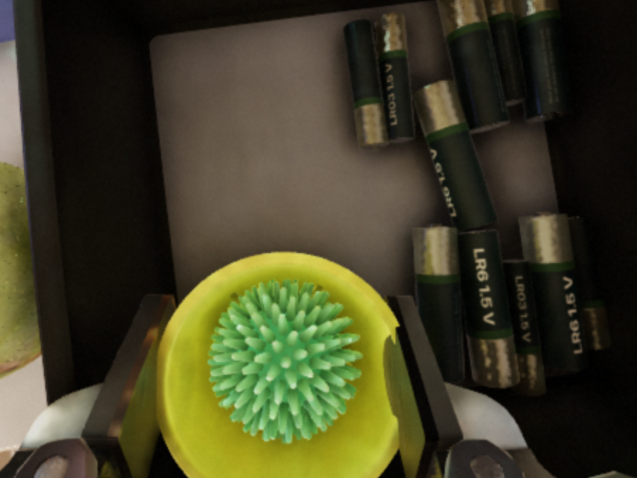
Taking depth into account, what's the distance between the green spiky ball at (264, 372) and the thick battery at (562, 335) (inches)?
3.9
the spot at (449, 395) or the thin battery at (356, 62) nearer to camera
spot at (449, 395)
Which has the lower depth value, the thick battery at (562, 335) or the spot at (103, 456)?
spot at (103, 456)
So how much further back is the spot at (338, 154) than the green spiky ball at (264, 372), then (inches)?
1.9
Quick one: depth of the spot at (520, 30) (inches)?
5.4
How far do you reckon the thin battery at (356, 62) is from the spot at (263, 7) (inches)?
1.6
